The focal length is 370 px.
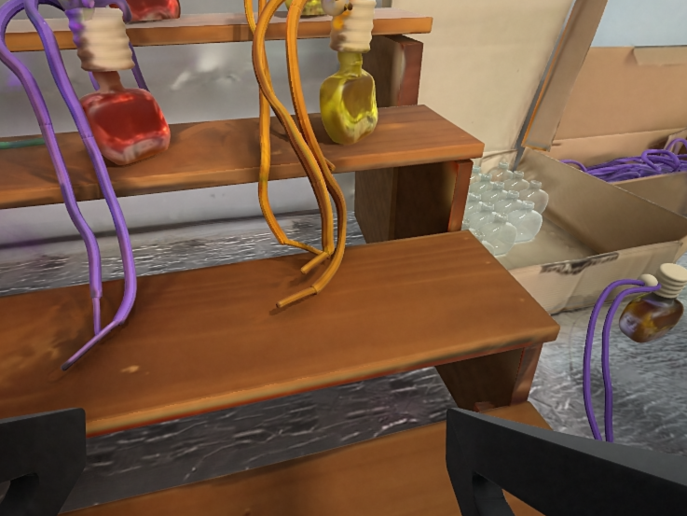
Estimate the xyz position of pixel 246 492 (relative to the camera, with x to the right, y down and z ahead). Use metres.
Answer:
(-0.040, 0.094, 0.155)

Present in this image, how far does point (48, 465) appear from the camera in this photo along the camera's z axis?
0.074m

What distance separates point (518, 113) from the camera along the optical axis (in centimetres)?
44.4

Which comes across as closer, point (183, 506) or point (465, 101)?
point (183, 506)

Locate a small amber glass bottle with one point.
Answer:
[643,325]

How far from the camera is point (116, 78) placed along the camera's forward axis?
0.500 ft

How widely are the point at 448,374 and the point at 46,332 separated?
22.5 centimetres

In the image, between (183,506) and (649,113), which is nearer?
(183,506)

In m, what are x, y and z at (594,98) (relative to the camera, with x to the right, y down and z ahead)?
(0.301, -0.194, 0.455)

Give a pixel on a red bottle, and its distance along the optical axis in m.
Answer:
(111, 109), 0.150 m

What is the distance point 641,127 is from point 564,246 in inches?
10.37

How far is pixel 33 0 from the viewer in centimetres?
12.2

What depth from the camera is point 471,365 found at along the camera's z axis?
220 mm

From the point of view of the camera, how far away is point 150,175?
0.155m

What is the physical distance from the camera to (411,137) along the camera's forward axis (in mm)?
196

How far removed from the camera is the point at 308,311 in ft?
0.542

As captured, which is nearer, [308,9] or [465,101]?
[308,9]

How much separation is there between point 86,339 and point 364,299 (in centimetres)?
11.9
